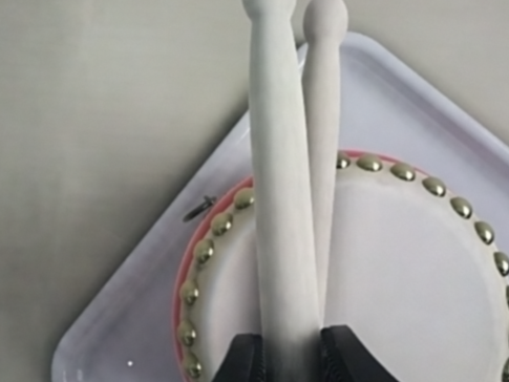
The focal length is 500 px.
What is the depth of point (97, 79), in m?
0.283
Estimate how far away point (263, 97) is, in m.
0.120
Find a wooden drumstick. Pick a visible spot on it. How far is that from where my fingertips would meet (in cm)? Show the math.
Where the fingertips would meet: pixel (293, 366), depth ≈ 12.2 cm
Wooden drumstick: pixel (302, 354), depth ≈ 11.6 cm
Ahead = object depth - fingertip depth = 11.6 - 12.2 = -0.6 cm
Right of the fingertips ≈ 0.2 cm
Down from the fingertips ≈ -0.4 cm
Straight-line distance = sqrt(ahead^2 + right^2 + down^2) = sqrt((-0.6)^2 + 0.2^2 + (-0.4)^2) = 0.7 cm
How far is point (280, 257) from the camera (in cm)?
11.7
